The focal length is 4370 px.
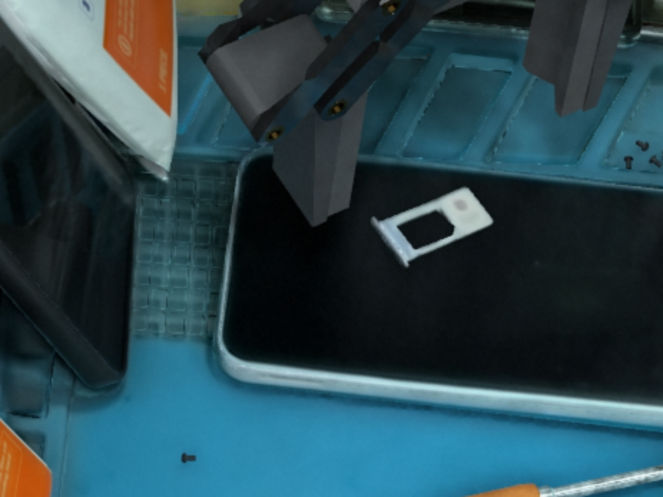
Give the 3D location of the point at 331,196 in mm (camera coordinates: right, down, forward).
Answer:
(0, -14, 1216)

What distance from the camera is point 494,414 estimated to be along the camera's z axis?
1236mm

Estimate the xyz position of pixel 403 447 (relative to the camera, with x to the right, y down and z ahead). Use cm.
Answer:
(2.0, 5.6, 122.7)

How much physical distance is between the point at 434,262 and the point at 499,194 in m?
0.03

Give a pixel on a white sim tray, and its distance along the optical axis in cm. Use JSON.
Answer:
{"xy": [460, 216], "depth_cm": 126.1}

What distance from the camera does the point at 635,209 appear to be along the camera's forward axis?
1268 mm

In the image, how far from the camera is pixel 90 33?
1.24 metres

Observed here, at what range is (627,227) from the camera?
1.26 metres

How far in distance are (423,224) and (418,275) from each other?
0.061 ft

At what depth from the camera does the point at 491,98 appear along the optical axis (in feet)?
4.28

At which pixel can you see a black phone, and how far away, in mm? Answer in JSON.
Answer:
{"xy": [550, 321], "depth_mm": 1242}

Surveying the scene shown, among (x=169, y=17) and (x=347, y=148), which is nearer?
(x=347, y=148)

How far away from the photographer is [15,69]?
1.21 metres

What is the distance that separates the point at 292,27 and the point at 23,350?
133 millimetres

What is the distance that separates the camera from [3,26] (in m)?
1.21

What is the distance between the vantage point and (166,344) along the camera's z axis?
48.91 inches

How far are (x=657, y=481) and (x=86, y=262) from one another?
17.2 cm

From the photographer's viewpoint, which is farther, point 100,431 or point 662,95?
point 662,95
